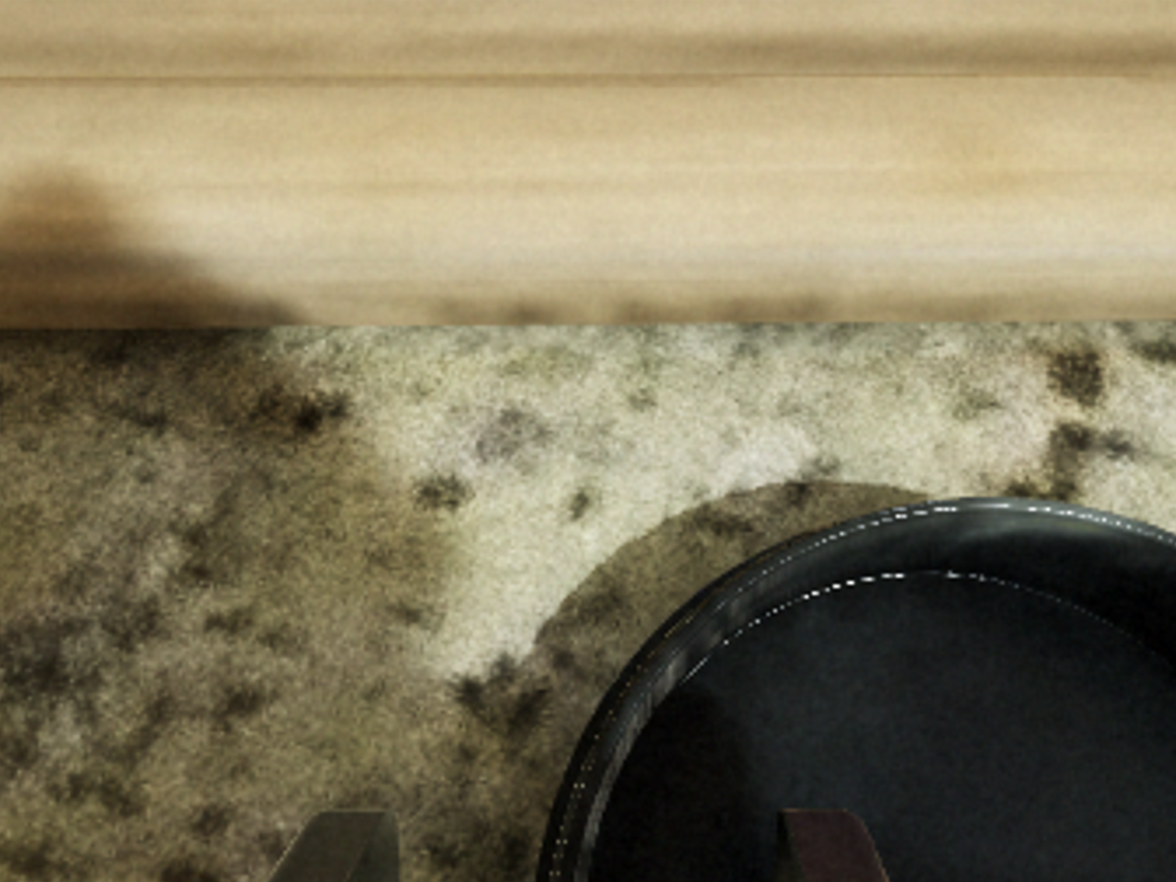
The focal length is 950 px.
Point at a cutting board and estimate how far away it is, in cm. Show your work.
Position in the image: (414, 250)
Edges: (649, 77), (649, 324)
Size in pixels = 324 - 77 = 247 px
Real size ≈ 3.3 cm
Depth = focal length × real size / size in pixels = 950 × 3.3 / 247 = 12.7 cm
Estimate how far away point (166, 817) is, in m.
0.116
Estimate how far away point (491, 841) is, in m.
0.115
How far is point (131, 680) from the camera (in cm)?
12.1
